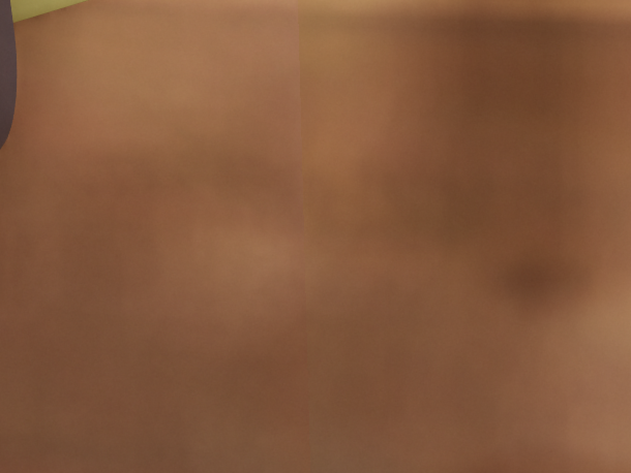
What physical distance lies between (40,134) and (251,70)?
4.2 cm

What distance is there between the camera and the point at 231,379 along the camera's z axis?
0.914ft

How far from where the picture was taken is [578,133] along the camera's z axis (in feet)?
0.812

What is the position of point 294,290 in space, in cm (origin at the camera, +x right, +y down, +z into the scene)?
(-0.4, 1.0, 26.9)

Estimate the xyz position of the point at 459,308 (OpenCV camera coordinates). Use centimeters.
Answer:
(2.6, 1.3, 26.4)

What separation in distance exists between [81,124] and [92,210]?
1.7cm

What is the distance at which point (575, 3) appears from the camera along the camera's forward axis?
239mm

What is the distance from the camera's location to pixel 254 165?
26.0cm

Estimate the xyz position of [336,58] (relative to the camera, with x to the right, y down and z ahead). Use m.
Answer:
(0.004, -0.031, 0.250)

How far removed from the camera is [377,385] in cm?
27.4

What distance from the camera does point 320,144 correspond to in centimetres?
25.6

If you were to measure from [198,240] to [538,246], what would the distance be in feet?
0.202

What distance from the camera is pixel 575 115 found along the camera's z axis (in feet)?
0.808

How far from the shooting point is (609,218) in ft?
0.829

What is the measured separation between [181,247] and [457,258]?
51mm

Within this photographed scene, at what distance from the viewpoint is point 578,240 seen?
25.5cm
